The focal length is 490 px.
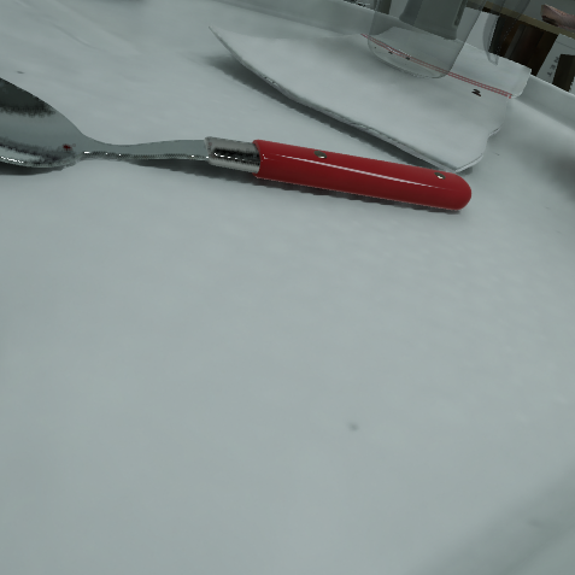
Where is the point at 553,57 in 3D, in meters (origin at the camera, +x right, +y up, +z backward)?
(0.874, 0.755, -1.523)

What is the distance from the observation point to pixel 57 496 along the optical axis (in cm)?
6.6

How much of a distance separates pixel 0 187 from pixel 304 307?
7.3 cm

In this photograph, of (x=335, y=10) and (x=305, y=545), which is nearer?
(x=305, y=545)

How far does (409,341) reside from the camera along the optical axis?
11.1 centimetres

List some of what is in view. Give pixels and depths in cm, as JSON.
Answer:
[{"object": "clear cup", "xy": [408, 23], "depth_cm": 33.1}, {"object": "white towel", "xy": [438, 105], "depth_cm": 29.3}]

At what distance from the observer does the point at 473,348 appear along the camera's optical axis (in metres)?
0.116

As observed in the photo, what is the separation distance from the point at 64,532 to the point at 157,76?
0.187 meters

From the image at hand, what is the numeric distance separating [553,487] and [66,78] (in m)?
0.188

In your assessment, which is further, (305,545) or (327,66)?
(327,66)

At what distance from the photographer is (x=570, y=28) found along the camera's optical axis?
5.191 ft

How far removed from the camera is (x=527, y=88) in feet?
1.539

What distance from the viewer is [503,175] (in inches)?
9.54

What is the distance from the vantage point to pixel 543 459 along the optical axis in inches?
3.66

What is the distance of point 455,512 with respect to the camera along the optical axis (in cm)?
7.9

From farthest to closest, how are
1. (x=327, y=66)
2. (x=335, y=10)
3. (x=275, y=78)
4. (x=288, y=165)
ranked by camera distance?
(x=335, y=10), (x=327, y=66), (x=275, y=78), (x=288, y=165)

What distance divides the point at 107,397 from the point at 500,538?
6.6cm

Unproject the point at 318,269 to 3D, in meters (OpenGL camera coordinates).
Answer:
(0.008, 0.005, -0.124)
